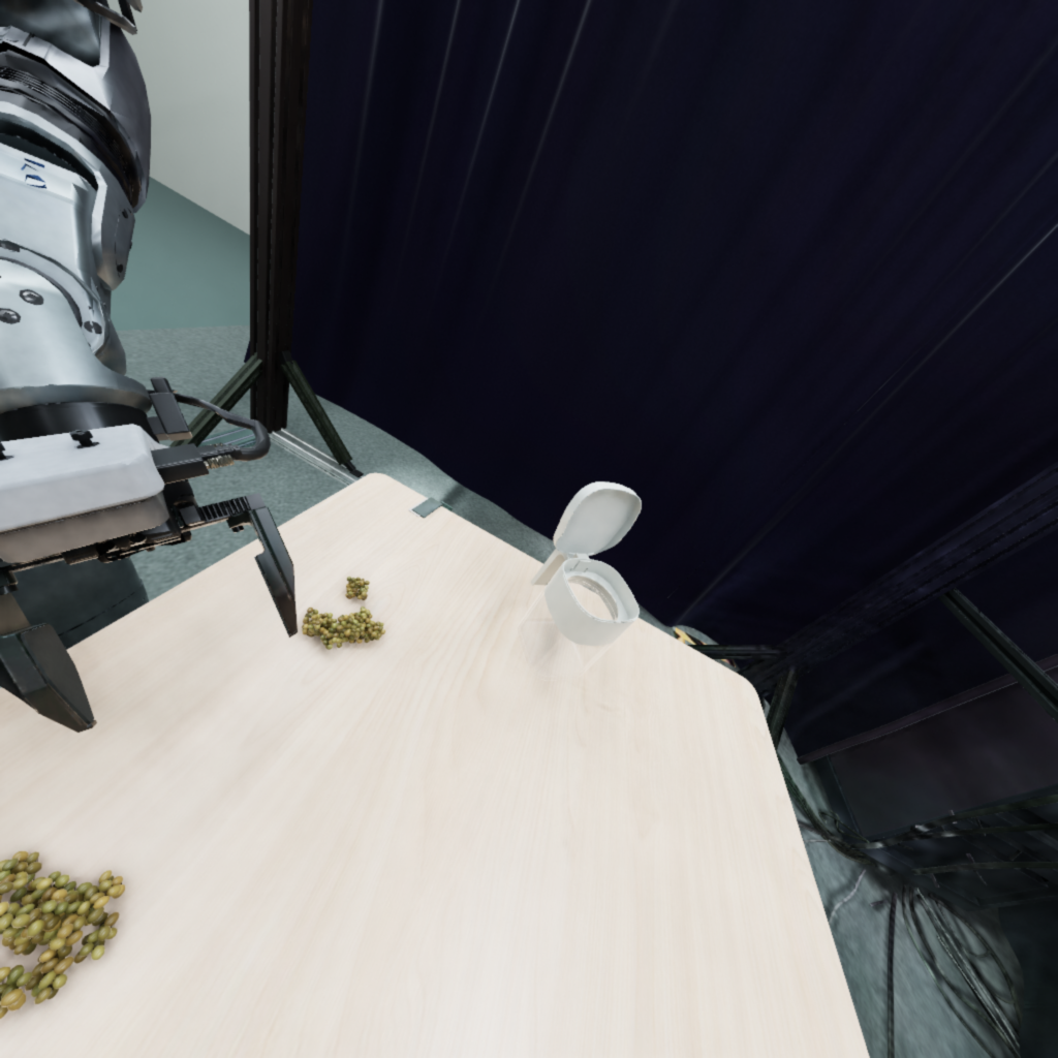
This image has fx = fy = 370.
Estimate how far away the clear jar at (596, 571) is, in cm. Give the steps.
True size ≈ 20.0 cm
Endpoints: (544, 680), (635, 493)
Apparent size = √((635 - 544)² + (680 - 493)²) = 208 px
Depth = focal length · true size / apparent size = 370 · 20.0 / 208 = 35.6 cm
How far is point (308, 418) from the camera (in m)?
1.54
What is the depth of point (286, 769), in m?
0.23
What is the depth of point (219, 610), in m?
0.28
